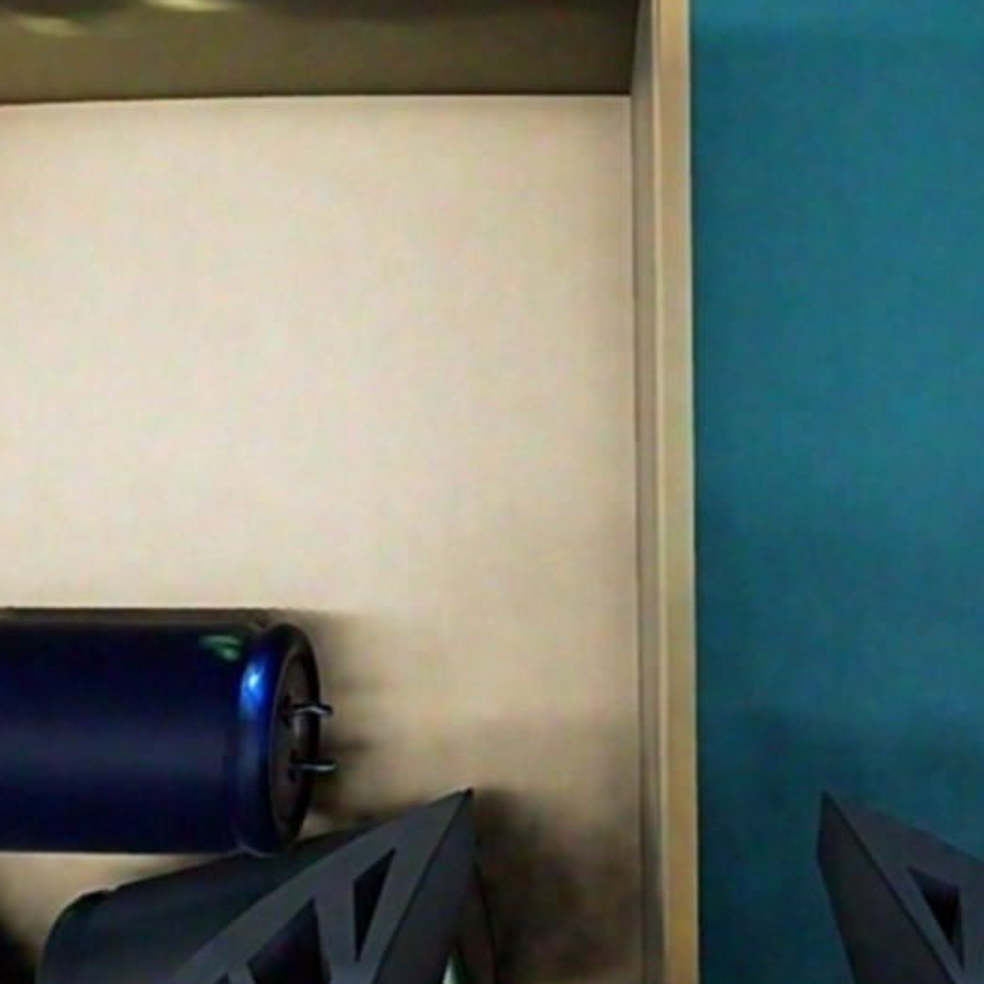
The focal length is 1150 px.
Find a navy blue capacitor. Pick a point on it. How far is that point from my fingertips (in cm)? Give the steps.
Where the fingertips would meet: at (643, 866), depth ≈ 14.8 cm
Navy blue capacitor: at (184, 696), depth ≈ 16.3 cm
Ahead = object depth − fingertip depth = 16.3 − 14.8 = 1.5 cm
Right of the fingertips ≈ -6.5 cm
Down from the fingertips ≈ -1.9 cm
Straight-line distance = √(ahead² + right² + down²) = √(1.5² + (-6.5)² + (-1.9)²) = 6.9 cm
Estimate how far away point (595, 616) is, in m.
0.195
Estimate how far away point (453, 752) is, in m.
0.196
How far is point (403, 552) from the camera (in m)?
0.195
